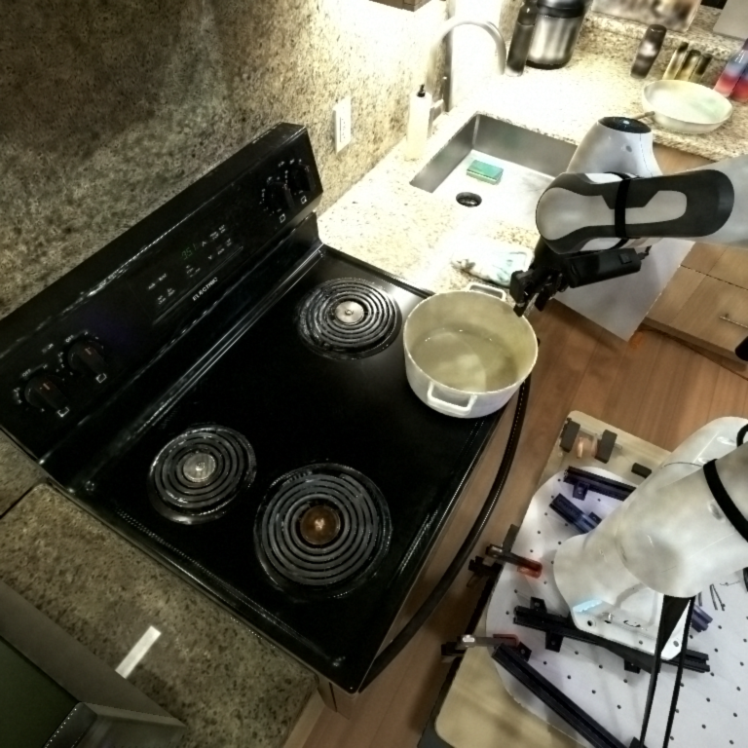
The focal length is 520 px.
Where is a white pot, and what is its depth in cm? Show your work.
Position in the image: (447, 367)
Edges: (406, 372), (533, 330)
Size in the image = sqrt((533 - 406)^2 + (372 - 330)^2) = 134 px
Real size: about 25.5 cm
Depth = focal length * real size / size in the image = 520 * 25.5 / 134 = 99.0 cm
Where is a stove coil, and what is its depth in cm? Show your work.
Position in the image: (349, 317)
Edges: (305, 320), (392, 307)
Size in the image = sqrt((392 - 305)^2 + (320 - 307)^2) = 88 px
Real size: about 19.1 cm
Depth = focal length * real size / size in the image = 520 * 19.1 / 88 = 112.9 cm
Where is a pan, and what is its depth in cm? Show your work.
Position in the image: (701, 112)
Edges: (641, 94), (728, 119)
Size in the image = sqrt((728 - 641)^2 + (119 - 94)^2) = 91 px
Real size: about 28.8 cm
Depth = focal length * real size / size in the image = 520 * 28.8 / 91 = 164.6 cm
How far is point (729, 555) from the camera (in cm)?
51.7
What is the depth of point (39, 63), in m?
0.644
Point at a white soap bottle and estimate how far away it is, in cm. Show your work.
Position in the image: (413, 142)
Edges: (414, 157), (421, 81)
Size in the image = sqrt((421 - 414)^2 + (157 - 81)^2) = 76 px
Real size: about 21.1 cm
Depth = focal length * real size / size in the image = 520 * 21.1 / 76 = 144.4 cm
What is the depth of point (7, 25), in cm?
59.7
